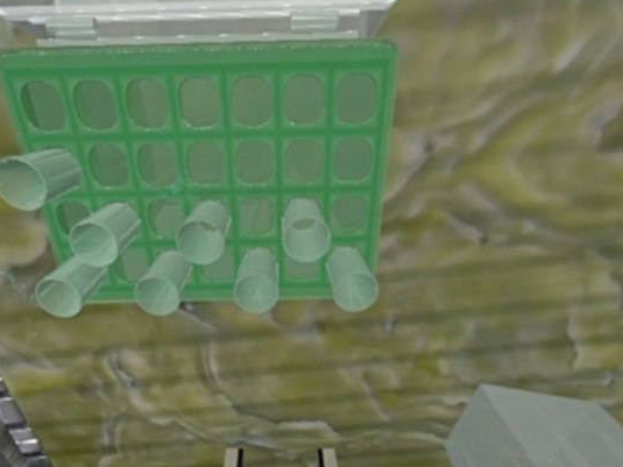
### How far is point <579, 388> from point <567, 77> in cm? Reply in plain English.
The segment joining point <579, 388> and point <567, 77> has a length of 26.3 centimeters.

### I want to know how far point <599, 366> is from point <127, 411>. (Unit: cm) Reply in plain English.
The straight-line distance between point <599, 366> and point <127, 411> is 42.7 centimeters.

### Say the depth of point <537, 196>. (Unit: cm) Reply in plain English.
From the viewpoint of this photo, point <537, 196> is 29.1 centimeters away.

